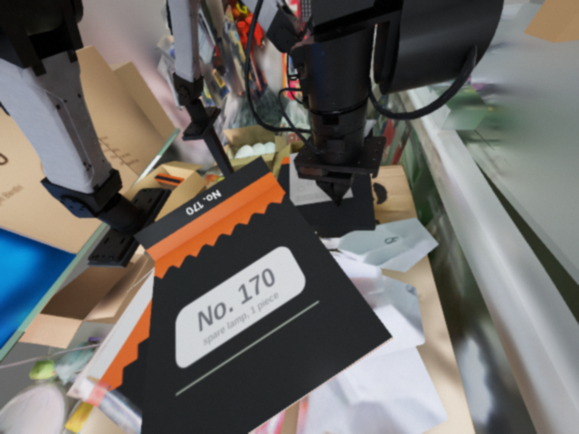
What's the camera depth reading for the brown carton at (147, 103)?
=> Roughly 1096 millimeters from the viewpoint.
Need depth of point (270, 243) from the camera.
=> About 173 millimeters.
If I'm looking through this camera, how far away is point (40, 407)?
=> Depth: 680 millimeters.
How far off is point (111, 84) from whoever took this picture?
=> Approximately 894 millimeters.
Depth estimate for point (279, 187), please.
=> Looks like 215 millimeters.
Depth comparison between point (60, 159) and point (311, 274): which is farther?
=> Point (60, 159), by depth.
